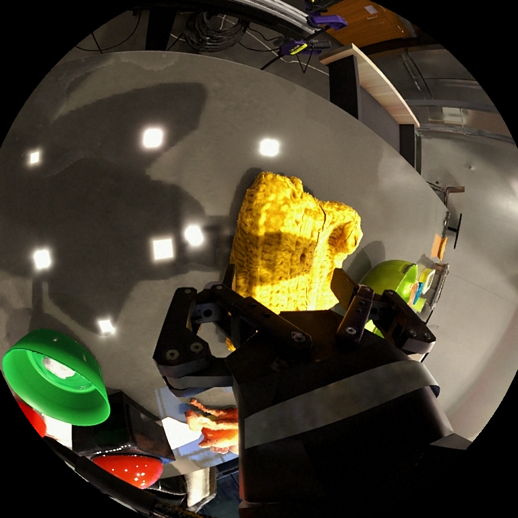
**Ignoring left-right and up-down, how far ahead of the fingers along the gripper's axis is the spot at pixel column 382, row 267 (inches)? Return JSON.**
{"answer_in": 3.5}

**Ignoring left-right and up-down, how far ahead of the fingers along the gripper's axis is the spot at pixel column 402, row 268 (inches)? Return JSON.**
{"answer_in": 2.6}

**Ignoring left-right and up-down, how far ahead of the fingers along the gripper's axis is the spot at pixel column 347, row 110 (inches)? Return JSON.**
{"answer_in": 9.3}

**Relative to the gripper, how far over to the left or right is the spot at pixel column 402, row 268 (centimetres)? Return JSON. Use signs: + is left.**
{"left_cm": -21.6}

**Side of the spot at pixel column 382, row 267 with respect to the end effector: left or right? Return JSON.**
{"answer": "right"}

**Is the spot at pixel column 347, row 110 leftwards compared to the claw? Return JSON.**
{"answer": false}

